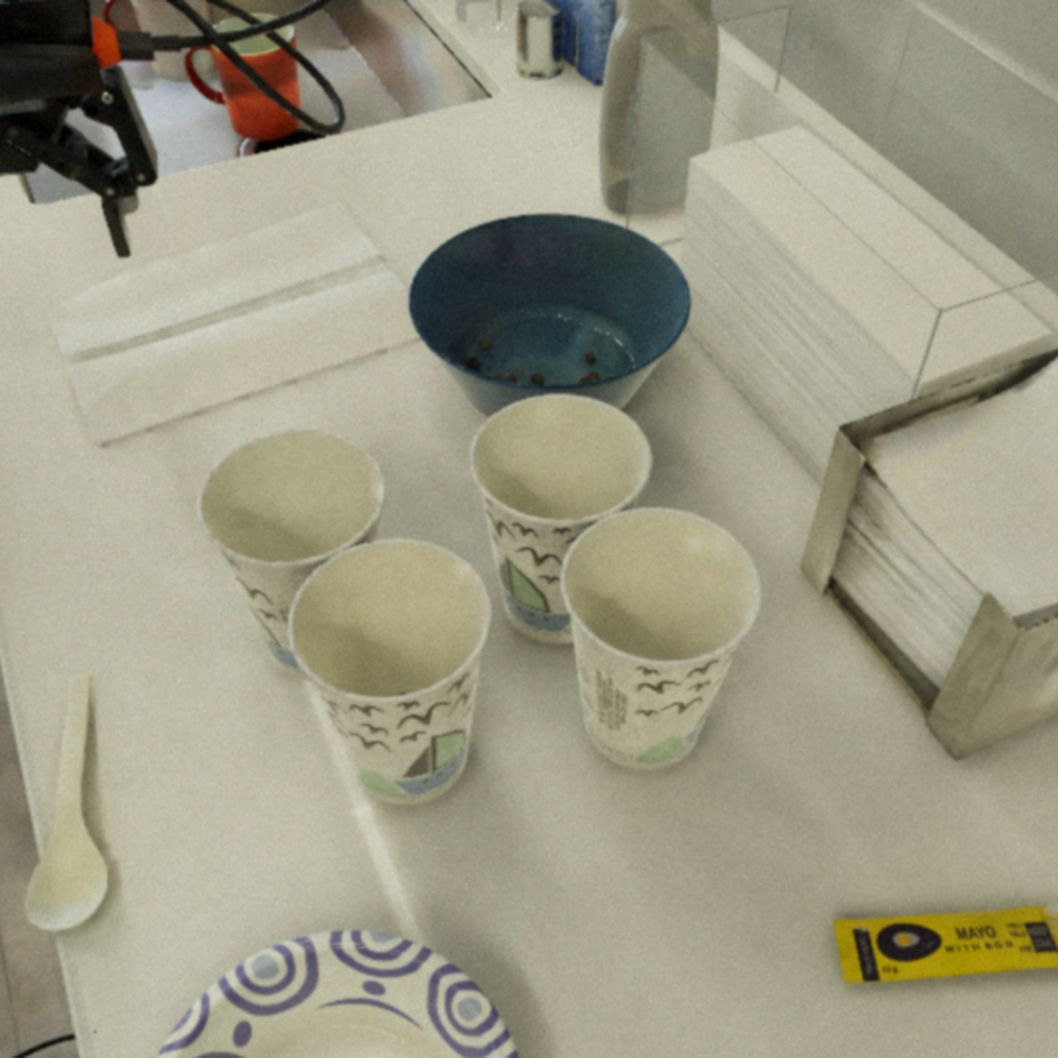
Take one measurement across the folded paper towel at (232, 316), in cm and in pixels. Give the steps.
True size ≈ 23.4 cm
Edges: (69, 370), (385, 266)
Apparent size = √((385 − 69)² + (370 − 266)²) = 333 px
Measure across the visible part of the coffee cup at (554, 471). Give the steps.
True size ≈ 11.0 cm
Edges: (501, 587), (589, 397)
Apparent size = √((589 − 501)² + (587 − 397)²) = 209 px
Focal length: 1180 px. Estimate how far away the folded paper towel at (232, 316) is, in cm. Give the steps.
Depth = focal length × true size ÷ apparent size = 1180 × 23.4 ÷ 333 = 82.9 cm
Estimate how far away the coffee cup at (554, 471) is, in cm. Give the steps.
Depth = focal length × true size ÷ apparent size = 1180 × 11.0 ÷ 209 = 62.1 cm
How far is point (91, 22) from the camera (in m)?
0.502
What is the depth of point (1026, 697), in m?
0.568
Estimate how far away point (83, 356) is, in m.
0.805
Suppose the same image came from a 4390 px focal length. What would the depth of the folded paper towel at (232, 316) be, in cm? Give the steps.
Depth = focal length × true size ÷ apparent size = 4390 × 23.4 ÷ 333 = 308.5 cm
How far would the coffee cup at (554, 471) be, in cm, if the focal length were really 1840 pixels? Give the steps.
Depth = focal length × true size ÷ apparent size = 1840 × 11.0 ÷ 209 = 96.8 cm
